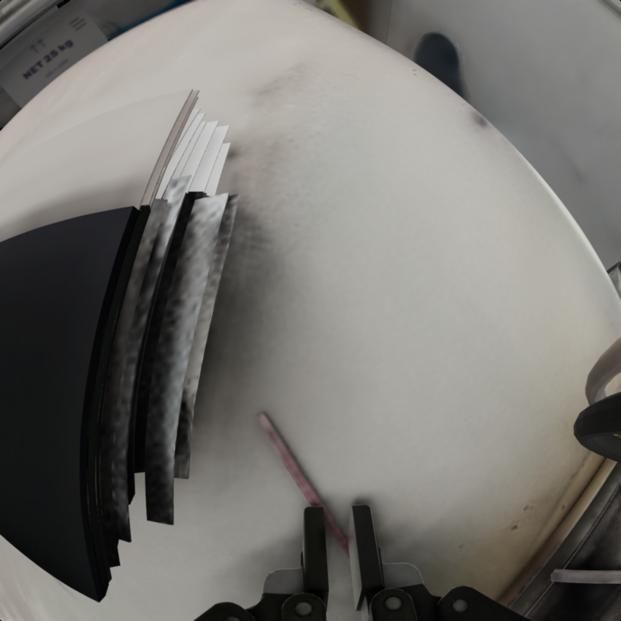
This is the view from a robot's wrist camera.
Q: is the thin pink stick near (x=291, y=463) behind pixel (x=7, y=201) depth-wise
Answer yes or no.
A: yes
Q: How much distance separates the camera from pixel (x=126, y=244)? (in cm) Roughly is fine.
A: 5 centimeters
Q: How far away does pixel (x=580, y=501) sit from the point where this was shot? (in cm) Roughly is fine.
A: 9 centimeters
